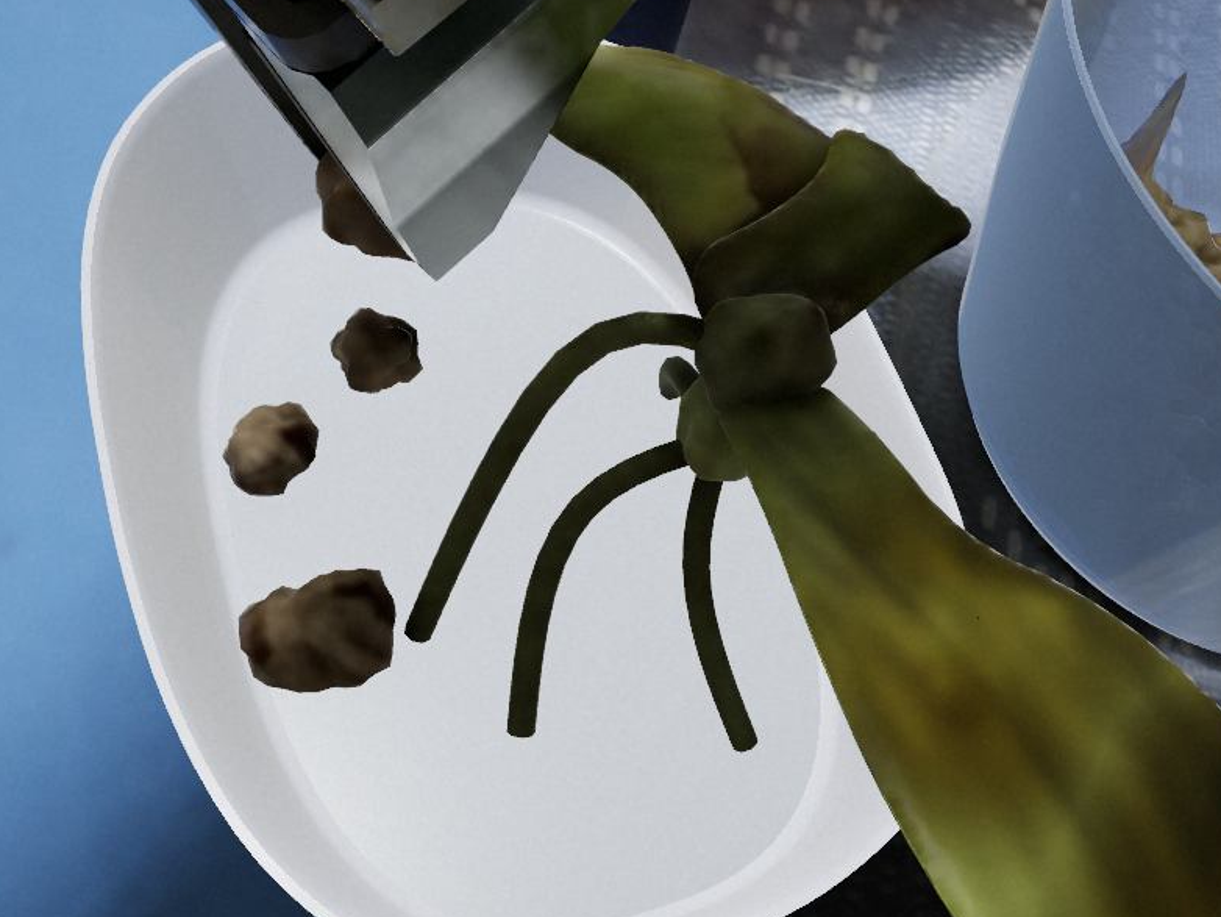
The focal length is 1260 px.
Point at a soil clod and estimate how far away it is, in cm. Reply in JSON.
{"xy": [280, 631], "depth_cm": 19.4}
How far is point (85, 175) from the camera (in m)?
0.24
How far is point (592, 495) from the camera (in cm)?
19.6
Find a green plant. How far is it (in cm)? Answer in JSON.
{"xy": [1112, 878], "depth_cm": 12.7}
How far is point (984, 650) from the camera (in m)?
0.14
